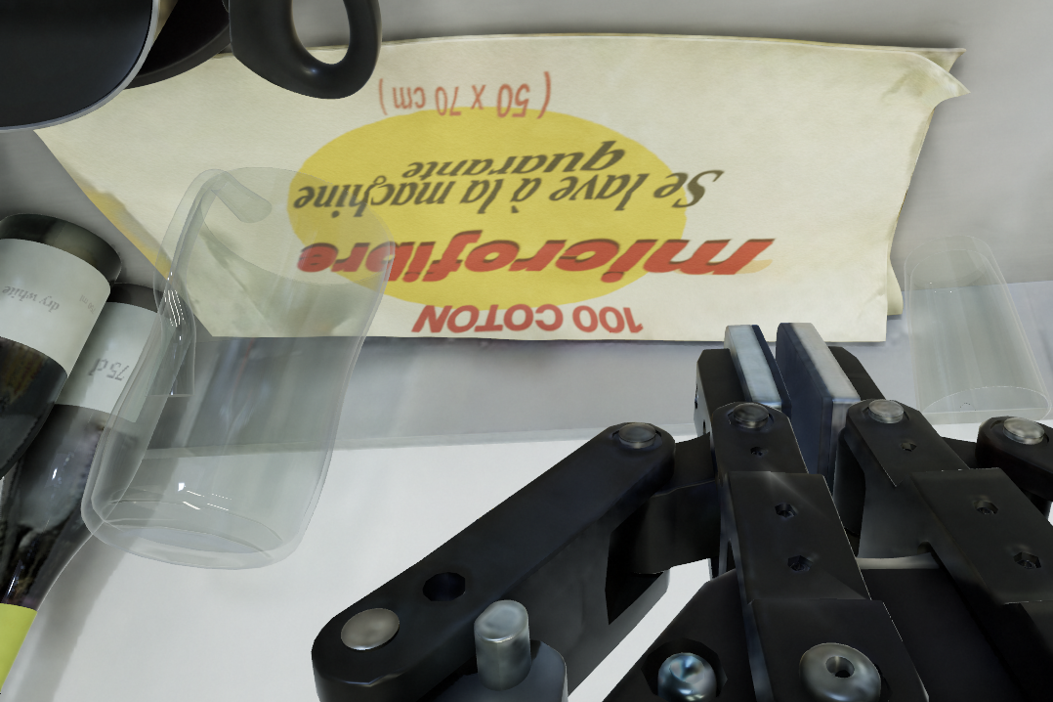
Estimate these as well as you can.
What would a ruler say the clear container near 169,462 is, lengthwise?
=> 23.2 cm
